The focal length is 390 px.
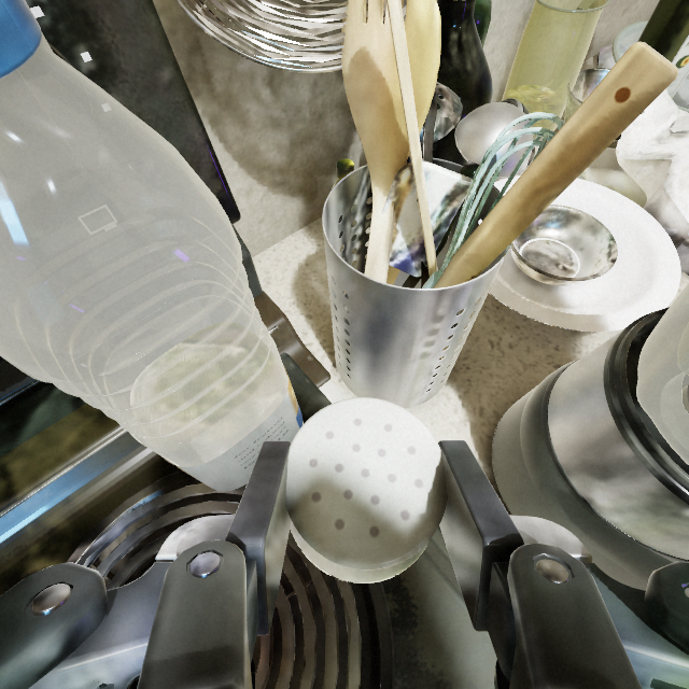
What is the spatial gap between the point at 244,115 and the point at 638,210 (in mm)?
442

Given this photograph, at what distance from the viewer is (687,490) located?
0.581ft

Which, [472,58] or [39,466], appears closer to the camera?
[39,466]

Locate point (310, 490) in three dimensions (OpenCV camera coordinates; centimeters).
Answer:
(-0.8, 3.5, 9.3)

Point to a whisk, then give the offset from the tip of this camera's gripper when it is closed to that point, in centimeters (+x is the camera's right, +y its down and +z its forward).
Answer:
(477, 177), offset (7.3, -13.4, 12.2)

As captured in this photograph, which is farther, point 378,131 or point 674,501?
point 378,131

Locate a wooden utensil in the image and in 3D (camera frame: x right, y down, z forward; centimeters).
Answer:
[412, 140], at (3.7, -11.2, 21.4)

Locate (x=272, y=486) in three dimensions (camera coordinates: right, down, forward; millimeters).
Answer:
(-15, 30, 82)

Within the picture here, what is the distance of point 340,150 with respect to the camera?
0.454m

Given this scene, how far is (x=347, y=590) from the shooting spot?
0.244m

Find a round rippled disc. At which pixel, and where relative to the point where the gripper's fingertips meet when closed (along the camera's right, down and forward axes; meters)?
[289,30], offset (-0.037, -0.215, 0.117)

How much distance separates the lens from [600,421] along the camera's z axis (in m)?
0.209

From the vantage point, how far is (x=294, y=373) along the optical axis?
33.6 centimetres

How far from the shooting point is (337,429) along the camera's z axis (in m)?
0.101

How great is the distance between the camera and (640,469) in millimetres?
192

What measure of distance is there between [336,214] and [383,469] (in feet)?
0.728

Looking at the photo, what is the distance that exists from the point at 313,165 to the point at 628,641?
1.525 feet

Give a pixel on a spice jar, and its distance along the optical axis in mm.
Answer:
[380, 473], 95 mm

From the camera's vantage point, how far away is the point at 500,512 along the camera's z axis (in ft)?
0.243

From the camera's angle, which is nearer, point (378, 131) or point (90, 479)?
point (378, 131)

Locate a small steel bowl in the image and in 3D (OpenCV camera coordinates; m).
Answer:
(591, 240), at (0.284, -0.120, 0.449)

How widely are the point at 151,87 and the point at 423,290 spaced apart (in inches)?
6.38
